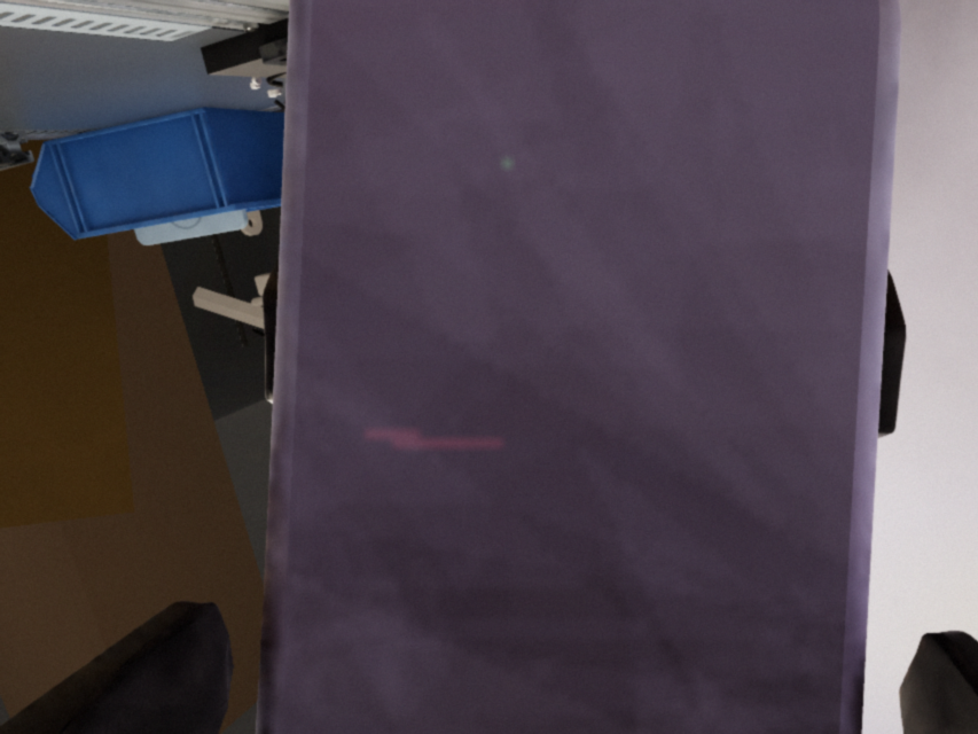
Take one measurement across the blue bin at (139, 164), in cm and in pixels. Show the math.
Actual span: about 10.8 cm
Opposite edges: (151, 118), (168, 222)
Span in the image = sqrt((168 - 151)^2 + (222 - 118)^2) = 105 px
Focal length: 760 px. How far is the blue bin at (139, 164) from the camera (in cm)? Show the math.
Depth = focal length * actual span / span in the image = 760 * 10.8 / 105 = 78.2 cm
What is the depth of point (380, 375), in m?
0.093
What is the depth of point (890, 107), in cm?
9.3
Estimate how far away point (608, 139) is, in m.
0.092
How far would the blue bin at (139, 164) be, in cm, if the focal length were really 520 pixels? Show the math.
Depth = focal length * actual span / span in the image = 520 * 10.8 / 105 = 53.5 cm
